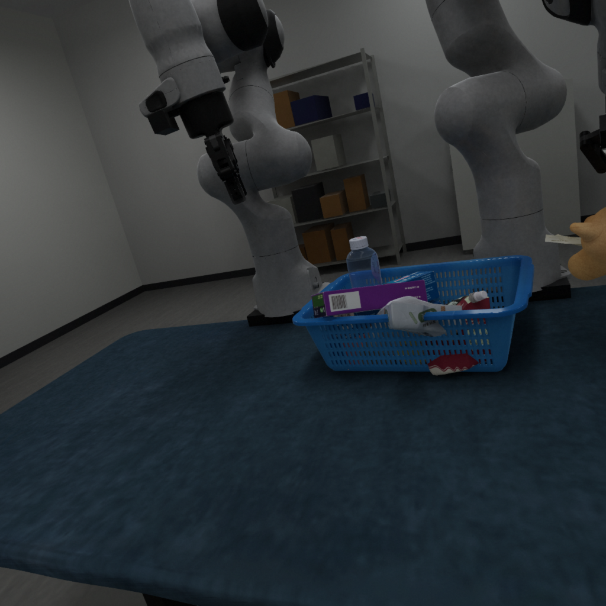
**Relative to the camera, is the blue basket @ [515, 267] nearer than the red pouch @ [453, 366]? Return a boolean.**
False

**Depth ordering question: the plush dinosaur @ [592, 226] in front of the purple toothpaste box @ [378, 296] relative to the camera? Return a boolean.**
True

**Can you tell me which is farther away, pixel [124, 505] or pixel [147, 437]?**
pixel [147, 437]

**Camera distance of pixel [180, 40]? Use millimetres. Just the number.**
666

**i need the depth for pixel [258, 286]
Use millimetres. Just the number.**
1102

**How far does pixel [287, 585] lie from the point of view of this shot? Use millimetres. Just the number.**
411

**Find the distance between pixel [515, 587] and the camera. Use millimetres. Just the number.**
362

**how far the red pouch @ [453, 366] from the blue basket @ [515, 267]
Use millimetres. Just the number.**
246

